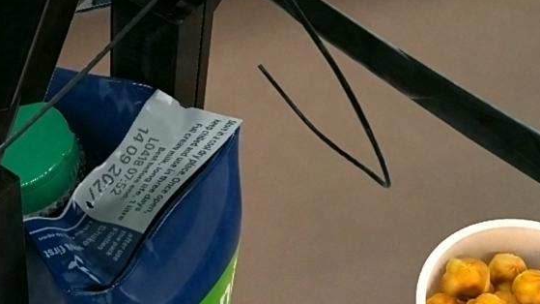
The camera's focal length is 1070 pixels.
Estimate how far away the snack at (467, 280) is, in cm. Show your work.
Real span: about 2.3 cm
Endpoints: (441, 280), (489, 280)
Span in the image = 489 - 441 = 48 px
Depth = focal length * real span / span in the image = 1070 * 2.3 / 48 = 51.3 cm
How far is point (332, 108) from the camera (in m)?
0.69
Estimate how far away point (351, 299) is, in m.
0.60
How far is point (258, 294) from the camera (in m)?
0.60
